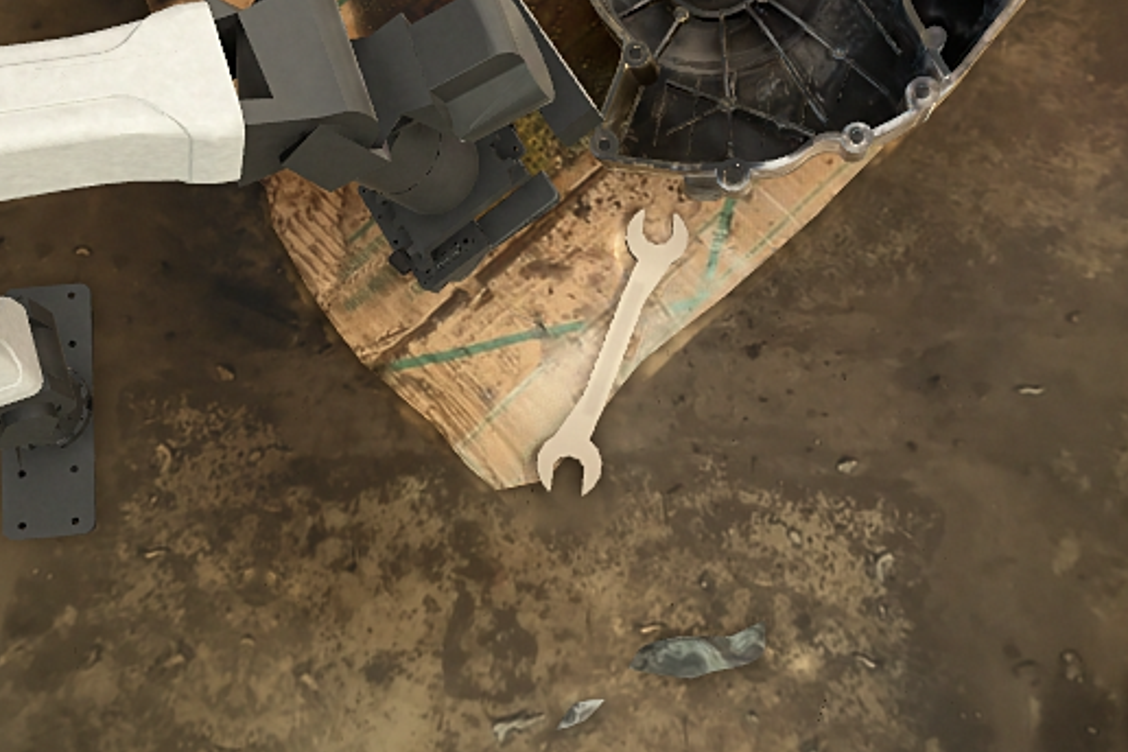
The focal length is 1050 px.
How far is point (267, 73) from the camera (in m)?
0.452
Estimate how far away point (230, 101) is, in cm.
44.0
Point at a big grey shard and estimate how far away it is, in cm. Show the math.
Position in the image: (689, 659)
Opposite edges: (627, 666), (765, 642)
Apparent size = √((765 − 627)² + (666 − 642)²) = 140 px
Real size ≈ 10.5 cm
Depth = focal length × real size ÷ apparent size = 1050 × 10.5 ÷ 140 = 78.8 cm
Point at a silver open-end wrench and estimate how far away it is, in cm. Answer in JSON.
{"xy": [656, 261], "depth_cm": 83.7}
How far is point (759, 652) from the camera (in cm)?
78.3
